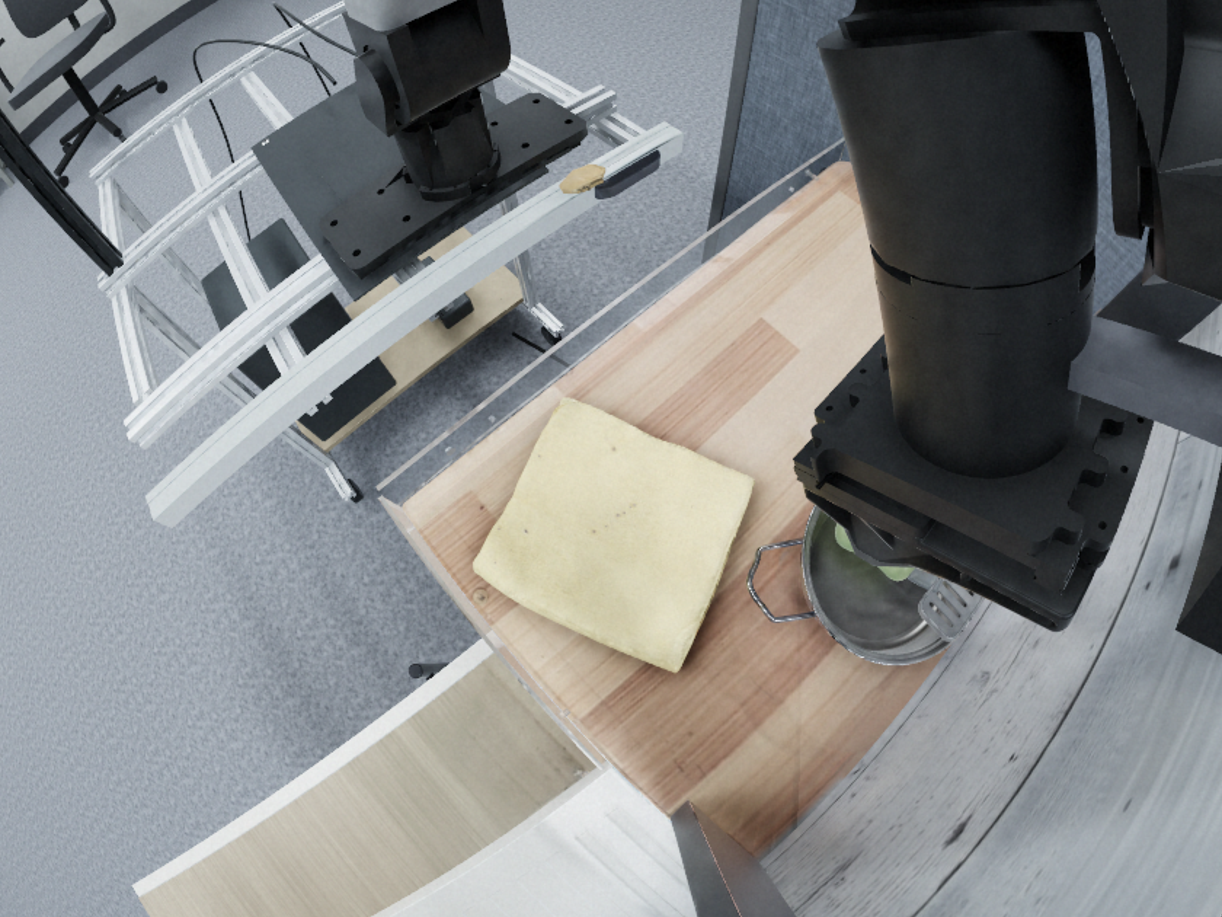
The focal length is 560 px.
The breadth of the yellow towel is about 10.3 centimetres.
